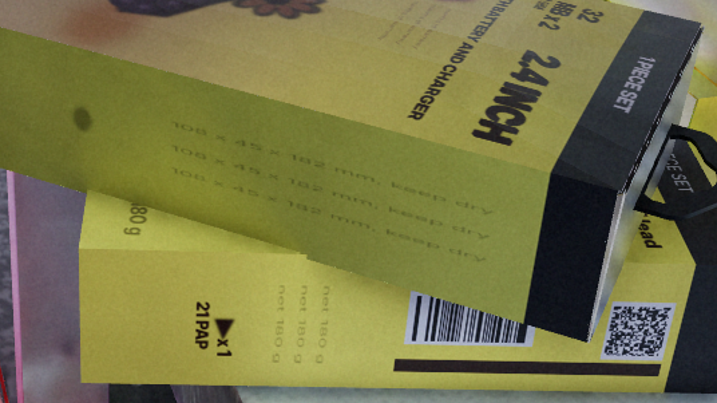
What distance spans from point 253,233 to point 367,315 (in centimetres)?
3.9

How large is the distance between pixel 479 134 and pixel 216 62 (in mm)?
72

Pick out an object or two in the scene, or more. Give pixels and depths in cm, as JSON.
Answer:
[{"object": "yellow box", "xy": [519, 87], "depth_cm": 37.0}]

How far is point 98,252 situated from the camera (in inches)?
14.63

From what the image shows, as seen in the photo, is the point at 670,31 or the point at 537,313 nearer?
the point at 537,313

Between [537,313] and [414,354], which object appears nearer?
[537,313]

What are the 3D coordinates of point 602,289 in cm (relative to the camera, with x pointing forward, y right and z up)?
(34.9, 5.9, -2.1)

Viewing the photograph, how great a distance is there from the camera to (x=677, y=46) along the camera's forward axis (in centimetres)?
40.3

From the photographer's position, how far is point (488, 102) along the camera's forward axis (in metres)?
0.362

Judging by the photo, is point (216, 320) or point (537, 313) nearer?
point (537, 313)

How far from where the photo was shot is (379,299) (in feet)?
1.270

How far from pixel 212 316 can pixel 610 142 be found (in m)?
0.116

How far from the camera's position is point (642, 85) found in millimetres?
379

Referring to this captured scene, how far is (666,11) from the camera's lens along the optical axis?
1.749 ft

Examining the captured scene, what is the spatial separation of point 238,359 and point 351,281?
0.129 feet

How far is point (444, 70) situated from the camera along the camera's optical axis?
37.4 centimetres

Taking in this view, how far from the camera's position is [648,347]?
40.4cm

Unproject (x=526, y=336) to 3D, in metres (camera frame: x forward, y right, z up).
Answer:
(0.398, 0.046, -0.037)
